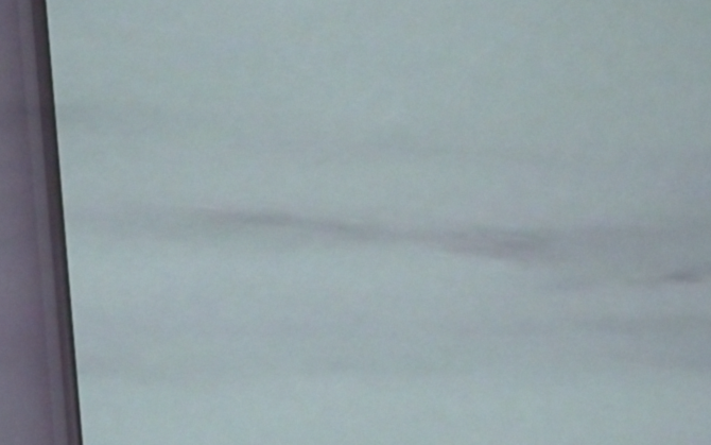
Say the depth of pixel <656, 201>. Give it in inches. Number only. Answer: 27.6
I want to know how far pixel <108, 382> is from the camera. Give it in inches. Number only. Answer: 25.9
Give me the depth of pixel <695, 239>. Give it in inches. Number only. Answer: 27.2
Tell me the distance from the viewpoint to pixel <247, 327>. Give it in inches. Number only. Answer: 26.4
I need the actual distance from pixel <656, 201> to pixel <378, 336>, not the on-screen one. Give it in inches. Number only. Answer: 2.1
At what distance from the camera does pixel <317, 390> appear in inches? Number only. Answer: 25.7
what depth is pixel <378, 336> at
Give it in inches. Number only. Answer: 26.3
